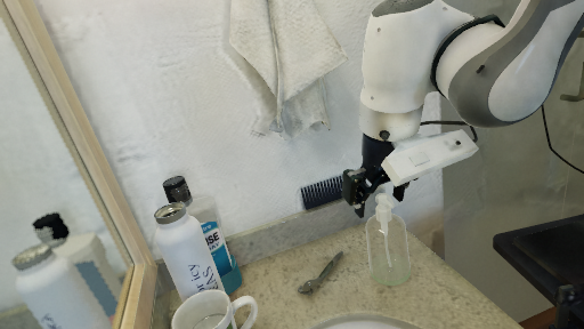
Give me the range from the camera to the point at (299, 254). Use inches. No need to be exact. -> 30 inches
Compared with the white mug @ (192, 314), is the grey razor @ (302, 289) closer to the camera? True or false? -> False
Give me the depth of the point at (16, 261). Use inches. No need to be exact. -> 12 inches
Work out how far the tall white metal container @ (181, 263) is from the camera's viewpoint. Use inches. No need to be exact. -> 21 inches
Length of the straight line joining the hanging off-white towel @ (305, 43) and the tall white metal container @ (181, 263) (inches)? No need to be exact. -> 16 inches
